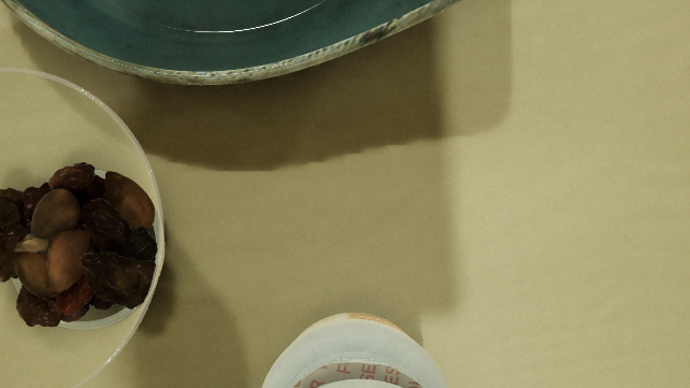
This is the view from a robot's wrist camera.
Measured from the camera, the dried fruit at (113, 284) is 9 inches away.
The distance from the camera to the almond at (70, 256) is 9 inches.
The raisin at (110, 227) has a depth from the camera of 9 inches.
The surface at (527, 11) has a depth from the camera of 10 inches.
